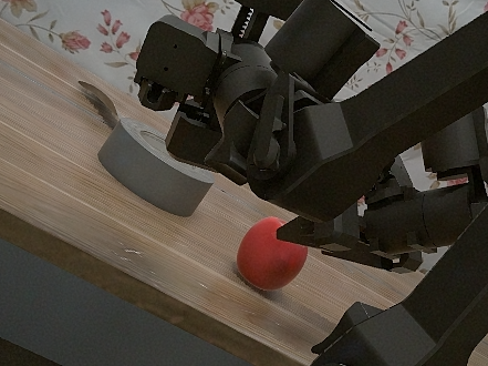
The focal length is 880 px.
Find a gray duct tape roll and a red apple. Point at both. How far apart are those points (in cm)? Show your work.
Gray duct tape roll: pixel (139, 168), depth ≈ 97.9 cm
Red apple: pixel (269, 273), depth ≈ 93.7 cm
Offset in the image plane ≈ 18.2 cm
Depth offset = 97.9 − 93.7 = 4.2 cm
Straight-line distance = √(offset in the image plane² + depth offset²) = √(18.2² + 4.2²) = 18.7 cm
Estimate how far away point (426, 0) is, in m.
1.57
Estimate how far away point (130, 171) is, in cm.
98.2
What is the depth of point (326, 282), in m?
1.18
